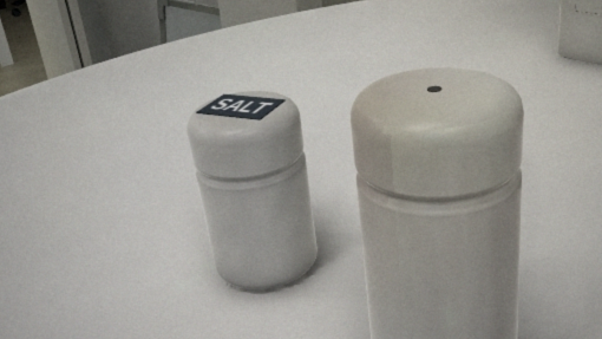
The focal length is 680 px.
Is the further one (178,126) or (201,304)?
(178,126)

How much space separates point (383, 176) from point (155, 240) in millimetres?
153

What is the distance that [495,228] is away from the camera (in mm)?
142

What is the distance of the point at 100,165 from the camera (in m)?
0.340

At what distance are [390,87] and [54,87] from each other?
360mm

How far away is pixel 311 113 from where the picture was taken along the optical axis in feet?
1.208

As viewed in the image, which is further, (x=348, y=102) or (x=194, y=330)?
(x=348, y=102)

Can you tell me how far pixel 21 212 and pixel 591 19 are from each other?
0.312 meters

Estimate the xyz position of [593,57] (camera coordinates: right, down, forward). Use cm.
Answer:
(16.7, -6.4, 38.4)

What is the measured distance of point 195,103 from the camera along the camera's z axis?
0.403m

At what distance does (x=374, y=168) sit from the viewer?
0.141 meters

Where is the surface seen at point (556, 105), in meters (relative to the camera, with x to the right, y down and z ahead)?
(0.129, -0.032, 0.341)

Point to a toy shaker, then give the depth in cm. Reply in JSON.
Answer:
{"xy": [459, 196], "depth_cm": 13.6}

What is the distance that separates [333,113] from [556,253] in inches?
6.34

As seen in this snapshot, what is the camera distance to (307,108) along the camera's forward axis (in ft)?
1.235

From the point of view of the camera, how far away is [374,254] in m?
0.153

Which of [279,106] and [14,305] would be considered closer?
[279,106]

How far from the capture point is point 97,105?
1.371 feet
